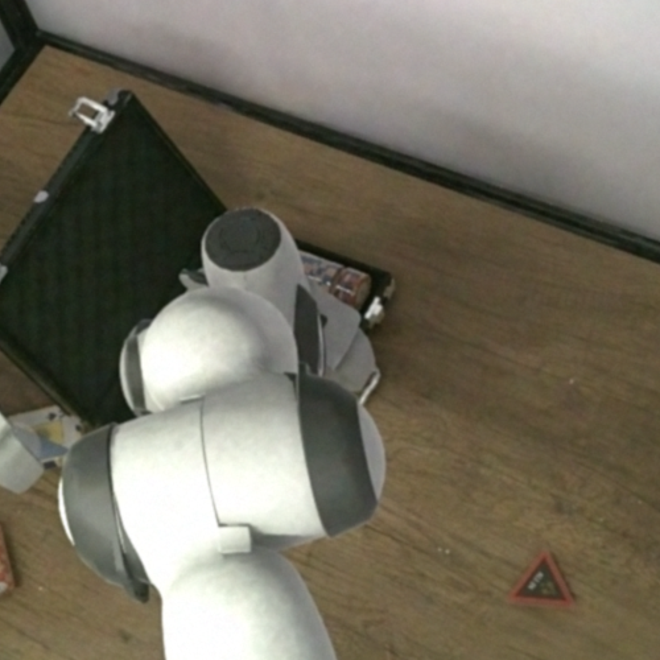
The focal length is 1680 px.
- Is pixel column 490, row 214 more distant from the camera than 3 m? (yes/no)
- No.
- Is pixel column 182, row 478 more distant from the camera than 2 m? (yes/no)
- No.
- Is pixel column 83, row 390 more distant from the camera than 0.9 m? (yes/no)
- Yes.
